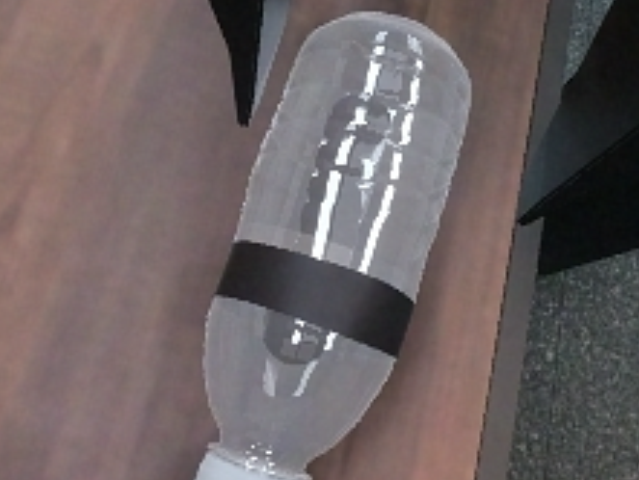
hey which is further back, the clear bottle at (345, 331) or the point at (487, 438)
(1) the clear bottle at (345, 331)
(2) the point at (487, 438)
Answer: 2
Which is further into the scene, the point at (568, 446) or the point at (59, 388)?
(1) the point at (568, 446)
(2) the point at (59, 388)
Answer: 1
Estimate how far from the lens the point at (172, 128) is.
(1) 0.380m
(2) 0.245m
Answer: 2
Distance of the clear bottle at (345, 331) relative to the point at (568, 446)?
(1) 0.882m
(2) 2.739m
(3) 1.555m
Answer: 1
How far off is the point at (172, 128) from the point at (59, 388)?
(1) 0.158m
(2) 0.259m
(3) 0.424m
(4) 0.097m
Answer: 4
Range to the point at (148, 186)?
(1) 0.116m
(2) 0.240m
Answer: 2
